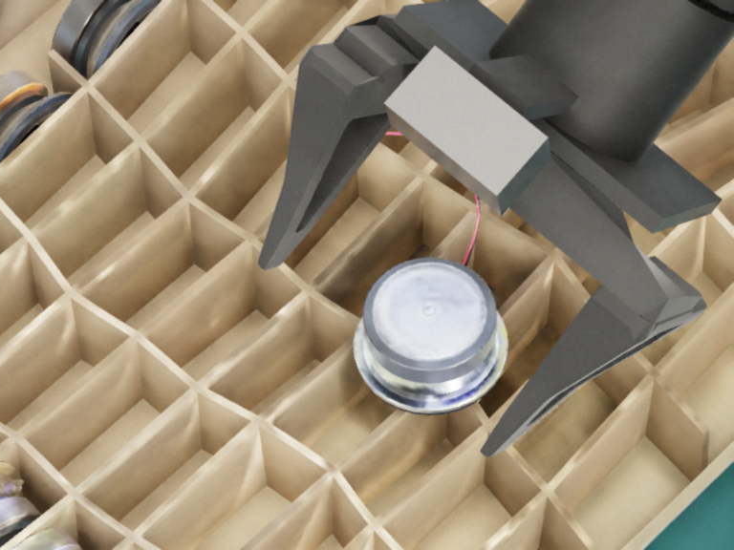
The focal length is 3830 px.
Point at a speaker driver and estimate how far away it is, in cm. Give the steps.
Location: (426, 328)
Endpoints: (403, 262), (452, 412)
Size in the image = sqrt((452 - 403)^2 + (412 - 262)^2) = 158 px
Actual size ≈ 5.4 cm
Distance = focal length * actual size / size in the image = 3830 * 5.4 / 158 = 130.9 cm
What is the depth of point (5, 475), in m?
1.30
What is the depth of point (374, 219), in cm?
139.2
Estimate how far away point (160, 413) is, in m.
1.35
